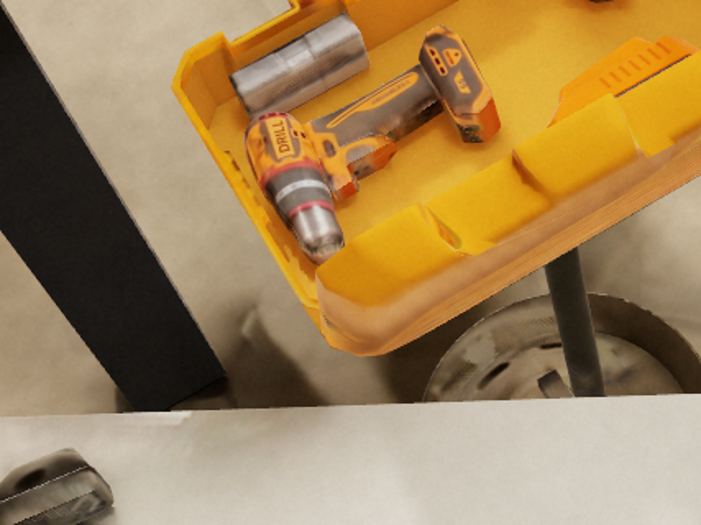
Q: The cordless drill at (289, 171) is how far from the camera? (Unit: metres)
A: 1.34 m
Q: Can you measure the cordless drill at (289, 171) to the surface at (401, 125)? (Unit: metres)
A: 0.11 m
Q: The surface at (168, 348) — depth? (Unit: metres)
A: 2.13 m
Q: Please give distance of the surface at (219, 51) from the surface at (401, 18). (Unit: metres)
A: 0.17 m
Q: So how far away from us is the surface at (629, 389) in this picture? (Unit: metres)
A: 2.00 m
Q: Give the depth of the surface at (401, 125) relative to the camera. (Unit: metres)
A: 1.37 m
